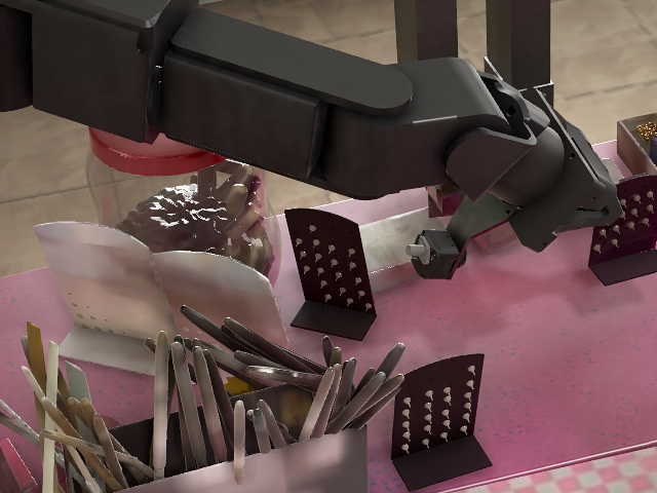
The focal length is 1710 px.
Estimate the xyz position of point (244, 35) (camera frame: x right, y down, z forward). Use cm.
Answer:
(-5.2, -13.1, 106.2)

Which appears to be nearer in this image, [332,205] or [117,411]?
[117,411]

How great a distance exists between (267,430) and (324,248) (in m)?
0.270

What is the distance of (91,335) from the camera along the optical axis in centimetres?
127.6

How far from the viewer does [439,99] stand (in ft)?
3.456

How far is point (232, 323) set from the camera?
1.027 m

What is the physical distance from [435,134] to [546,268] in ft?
0.950

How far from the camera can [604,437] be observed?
115.2cm

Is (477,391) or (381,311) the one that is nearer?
(477,391)

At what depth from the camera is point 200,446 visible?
40.32 inches

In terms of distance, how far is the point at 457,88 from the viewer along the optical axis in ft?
3.487

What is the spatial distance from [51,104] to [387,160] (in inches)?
8.54

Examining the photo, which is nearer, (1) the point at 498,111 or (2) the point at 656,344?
(1) the point at 498,111

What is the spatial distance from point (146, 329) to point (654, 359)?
14.45 inches

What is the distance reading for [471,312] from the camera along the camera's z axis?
1.268 meters

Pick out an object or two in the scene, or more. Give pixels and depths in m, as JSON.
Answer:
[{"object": "slender rounded stick", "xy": [364, 396], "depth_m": 0.995}, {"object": "black stud display stand", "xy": [445, 389], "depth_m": 1.100}]

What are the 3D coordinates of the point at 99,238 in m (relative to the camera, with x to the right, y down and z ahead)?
(-0.159, -0.005, 1.184)

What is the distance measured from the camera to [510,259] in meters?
1.317
